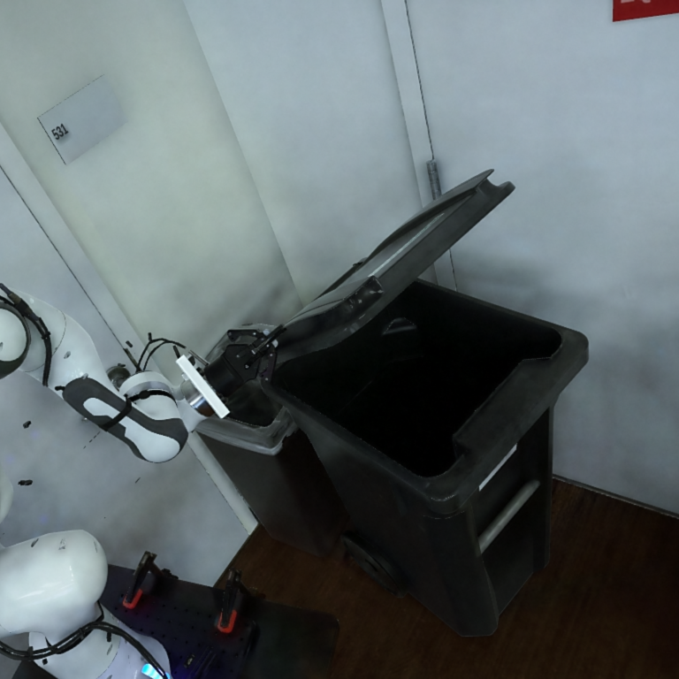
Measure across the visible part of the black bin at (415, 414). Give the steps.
Actual size ≈ 65.5 cm
Edge pixels: (333, 483), (588, 349)
Size in the image = √((588 − 333)² + (483 − 349)²) = 288 px
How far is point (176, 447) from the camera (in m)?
1.035
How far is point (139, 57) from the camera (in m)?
1.417
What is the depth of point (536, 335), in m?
1.237
